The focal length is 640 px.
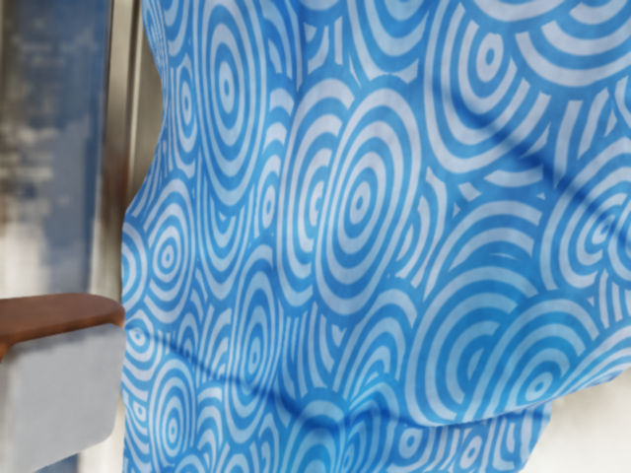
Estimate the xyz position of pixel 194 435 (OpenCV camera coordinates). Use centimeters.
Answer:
(-2.9, 4.7, 15.2)

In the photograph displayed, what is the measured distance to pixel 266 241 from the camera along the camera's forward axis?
13.1cm

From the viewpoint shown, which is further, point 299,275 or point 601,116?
point 299,275

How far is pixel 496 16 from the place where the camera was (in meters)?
0.11

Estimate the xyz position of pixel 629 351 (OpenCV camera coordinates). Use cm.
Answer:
(6.6, 2.4, 13.5)

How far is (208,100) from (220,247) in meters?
0.03

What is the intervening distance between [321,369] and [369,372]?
0.01 metres

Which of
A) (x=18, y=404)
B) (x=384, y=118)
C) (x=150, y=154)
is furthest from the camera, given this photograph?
(x=150, y=154)

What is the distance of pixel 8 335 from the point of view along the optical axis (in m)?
0.10

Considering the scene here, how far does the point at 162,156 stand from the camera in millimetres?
130

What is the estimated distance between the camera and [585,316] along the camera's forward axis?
12.5 centimetres

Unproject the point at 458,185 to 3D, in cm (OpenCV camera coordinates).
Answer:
(2.7, -1.0, 12.1)

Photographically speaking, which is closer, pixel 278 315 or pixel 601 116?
pixel 601 116

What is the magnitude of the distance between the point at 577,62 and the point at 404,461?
86mm

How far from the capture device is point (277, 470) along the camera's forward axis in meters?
0.14

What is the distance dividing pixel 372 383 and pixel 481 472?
33mm

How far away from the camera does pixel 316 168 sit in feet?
0.40

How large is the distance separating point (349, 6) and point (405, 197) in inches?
1.44

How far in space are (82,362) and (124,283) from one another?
0.04 m

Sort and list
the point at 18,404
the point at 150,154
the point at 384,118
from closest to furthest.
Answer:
the point at 18,404 → the point at 384,118 → the point at 150,154

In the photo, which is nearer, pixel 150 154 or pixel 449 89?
pixel 449 89

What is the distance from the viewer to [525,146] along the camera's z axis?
0.12 meters

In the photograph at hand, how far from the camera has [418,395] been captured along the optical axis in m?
0.13
